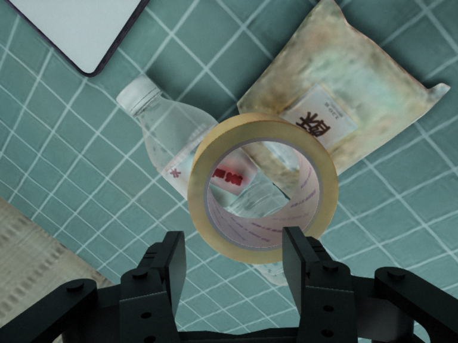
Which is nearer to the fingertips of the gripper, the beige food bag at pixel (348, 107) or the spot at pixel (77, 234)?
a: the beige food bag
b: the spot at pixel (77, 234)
a
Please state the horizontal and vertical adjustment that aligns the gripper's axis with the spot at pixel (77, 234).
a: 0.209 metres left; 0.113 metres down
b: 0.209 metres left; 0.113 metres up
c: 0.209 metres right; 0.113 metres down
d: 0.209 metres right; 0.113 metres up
a
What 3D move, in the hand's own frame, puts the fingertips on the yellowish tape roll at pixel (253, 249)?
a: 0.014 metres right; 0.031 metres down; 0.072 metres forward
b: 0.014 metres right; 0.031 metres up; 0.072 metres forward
a
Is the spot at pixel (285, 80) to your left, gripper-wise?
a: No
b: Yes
a
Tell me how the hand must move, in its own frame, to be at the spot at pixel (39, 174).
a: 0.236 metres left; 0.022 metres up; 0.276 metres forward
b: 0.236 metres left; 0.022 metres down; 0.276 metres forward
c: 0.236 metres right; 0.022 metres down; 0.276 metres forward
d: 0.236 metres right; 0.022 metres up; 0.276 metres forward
b
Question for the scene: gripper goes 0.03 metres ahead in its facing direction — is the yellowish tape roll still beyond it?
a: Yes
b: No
a
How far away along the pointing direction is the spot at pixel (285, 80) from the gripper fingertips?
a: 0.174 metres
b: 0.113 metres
b
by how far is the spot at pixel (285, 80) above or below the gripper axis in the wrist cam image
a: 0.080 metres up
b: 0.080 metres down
a
